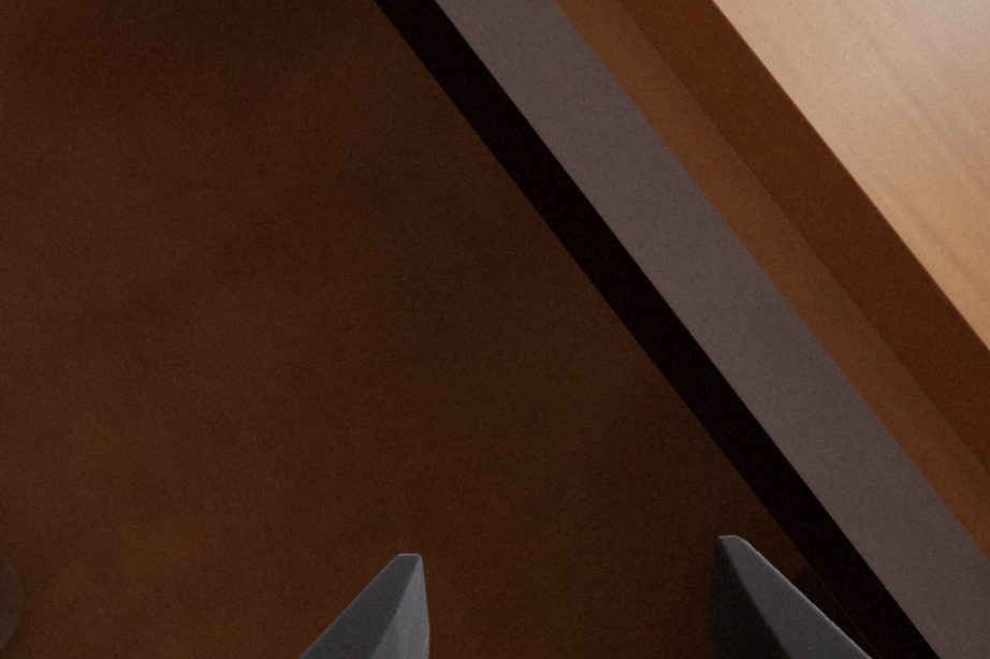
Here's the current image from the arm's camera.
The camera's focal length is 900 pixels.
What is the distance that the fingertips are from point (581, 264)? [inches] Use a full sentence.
The Euclidean distance from the gripper fingertips to point (581, 264) is 6.7 inches.
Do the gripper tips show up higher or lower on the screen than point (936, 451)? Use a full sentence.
The gripper tips are lower in the image.
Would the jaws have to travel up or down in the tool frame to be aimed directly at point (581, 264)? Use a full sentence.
In gripper coordinates, the vertical direction toward point (581, 264) is down.
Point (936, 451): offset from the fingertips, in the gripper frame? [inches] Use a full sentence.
In the end effector's own frame, reaching point (936, 451) takes a move of 3.2 inches to the right, 1.4 inches down and 3.1 inches forward.
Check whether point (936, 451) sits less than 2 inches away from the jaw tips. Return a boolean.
false
